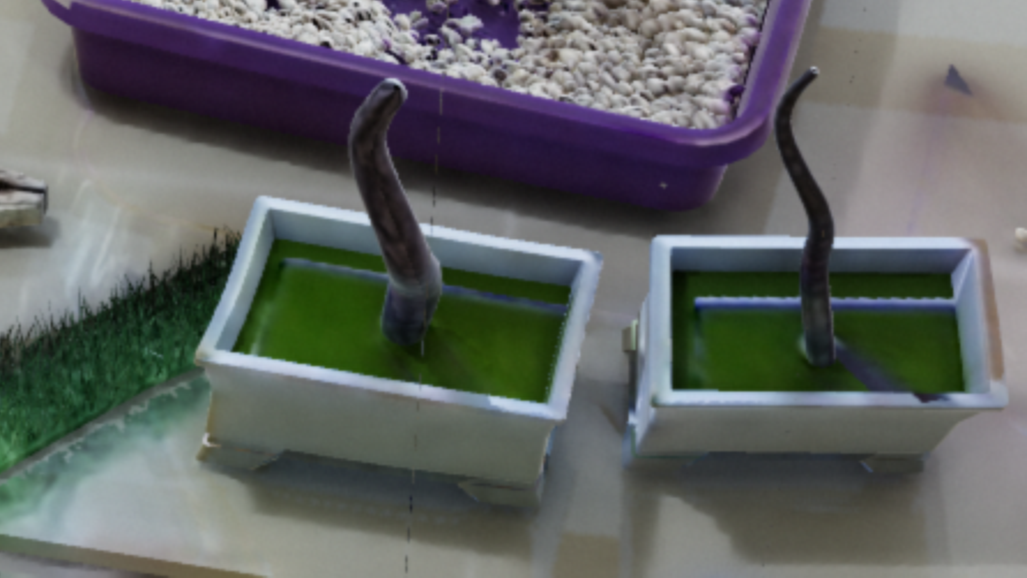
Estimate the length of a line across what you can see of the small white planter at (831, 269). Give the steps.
Physical span ≈ 10.3 cm
Edges: (649, 268), (992, 271)
Span in the image = √((992 - 649)² + (271 - 268)²) = 343 px
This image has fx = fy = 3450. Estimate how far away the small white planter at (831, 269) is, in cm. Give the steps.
Distance = focal length × physical span / span in the image = 3450 × 10.3 / 343 = 103.6 cm
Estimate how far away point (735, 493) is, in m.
1.033
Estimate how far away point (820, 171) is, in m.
1.141
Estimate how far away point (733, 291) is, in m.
1.040
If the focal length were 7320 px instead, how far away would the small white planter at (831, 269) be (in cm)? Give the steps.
Distance = focal length × physical span / span in the image = 7320 × 10.3 / 343 = 219.8 cm
